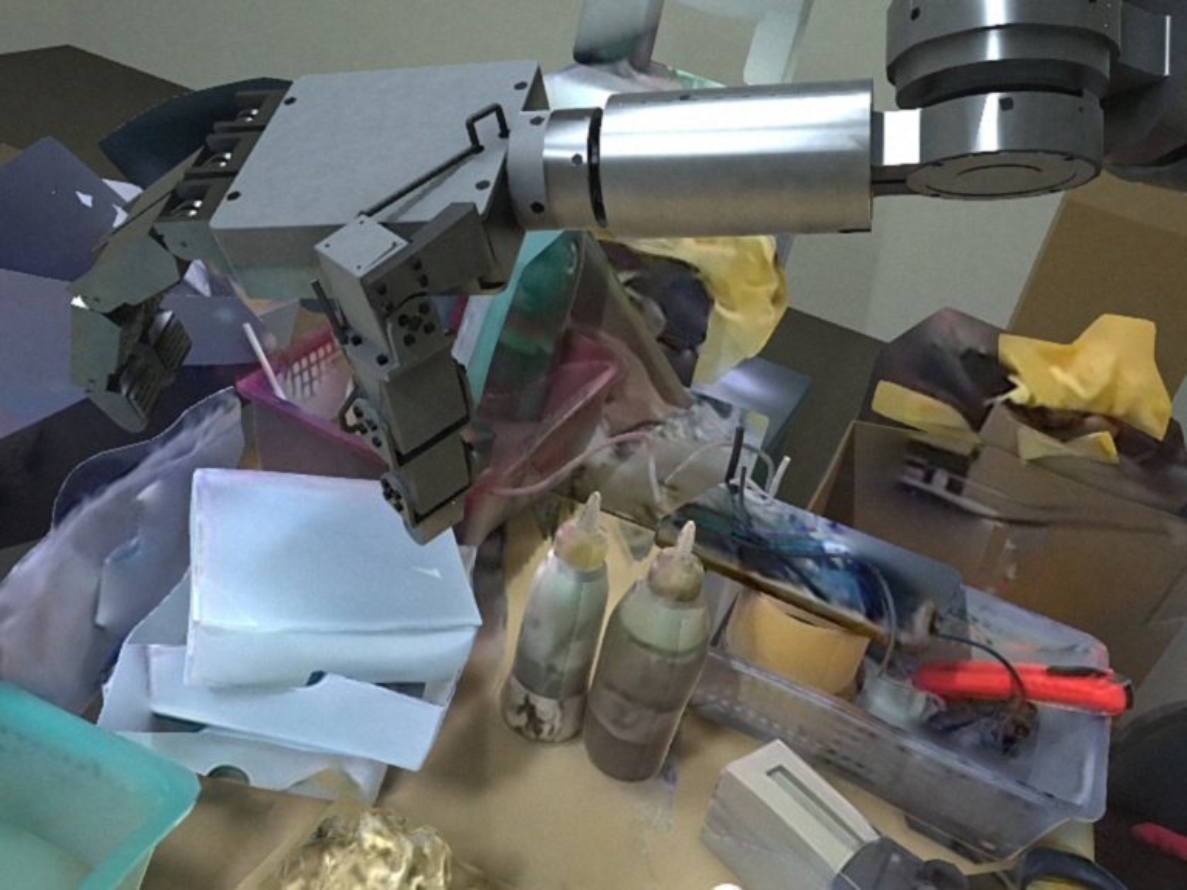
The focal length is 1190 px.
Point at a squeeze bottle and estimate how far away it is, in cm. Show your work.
Pixel: (558, 711)
Opposite edges: (518, 640), (594, 655)
Size in pixels = sqrt((594 - 518)^2 + (655 - 640)^2) = 77 px
True size: about 4.2 cm
Depth = focal length * true size / size in pixels = 1190 * 4.2 / 77 = 64.9 cm
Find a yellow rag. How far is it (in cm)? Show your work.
Pixel: (1101, 373)
Opposite edges: (1076, 409), (1099, 316)
Size in pixels = sqrt((1099 - 1076)^2 + (409 - 316)^2) = 96 px
True size: about 14.4 cm
Depth = focal length * true size / size in pixels = 1190 * 14.4 / 96 = 178.5 cm
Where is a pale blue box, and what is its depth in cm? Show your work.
Pixel: (320, 541)
Opposite edges: (191, 576), (471, 587)
Size in pixels = sqrt((471 - 191)^2 + (587 - 576)^2) = 280 px
True size: about 12.7 cm
Depth = focal length * true size / size in pixels = 1190 * 12.7 / 280 = 54.0 cm
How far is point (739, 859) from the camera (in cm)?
59.4
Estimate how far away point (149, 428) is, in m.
0.73
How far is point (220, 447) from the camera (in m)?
0.63
